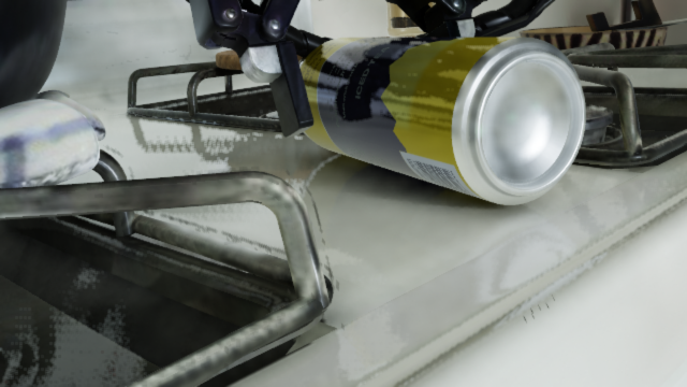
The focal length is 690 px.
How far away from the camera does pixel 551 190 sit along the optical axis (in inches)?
10.44

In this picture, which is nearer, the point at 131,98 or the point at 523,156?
the point at 523,156

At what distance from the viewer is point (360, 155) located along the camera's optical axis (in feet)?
0.993

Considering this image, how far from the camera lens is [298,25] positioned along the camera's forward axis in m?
0.801

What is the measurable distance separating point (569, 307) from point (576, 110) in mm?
118

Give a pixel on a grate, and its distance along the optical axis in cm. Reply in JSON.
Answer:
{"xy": [217, 72], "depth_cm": 52.3}

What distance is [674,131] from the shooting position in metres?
0.458

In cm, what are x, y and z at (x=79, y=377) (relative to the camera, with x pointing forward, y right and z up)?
(19.0, -7.2, -5.1)

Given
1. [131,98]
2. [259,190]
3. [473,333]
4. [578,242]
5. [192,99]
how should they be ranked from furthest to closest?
1. [131,98]
2. [192,99]
3. [578,242]
4. [259,190]
5. [473,333]

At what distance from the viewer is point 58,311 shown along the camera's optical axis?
23.9cm

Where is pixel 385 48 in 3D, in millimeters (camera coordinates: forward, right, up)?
(281, 17, 59)

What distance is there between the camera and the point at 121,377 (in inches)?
7.39

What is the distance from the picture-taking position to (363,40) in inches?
12.24

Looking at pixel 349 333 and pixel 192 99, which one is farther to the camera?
pixel 192 99

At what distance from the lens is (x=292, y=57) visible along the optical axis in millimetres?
293

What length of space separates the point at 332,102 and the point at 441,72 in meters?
0.075

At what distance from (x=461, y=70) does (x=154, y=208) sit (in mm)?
116

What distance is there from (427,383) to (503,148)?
139mm
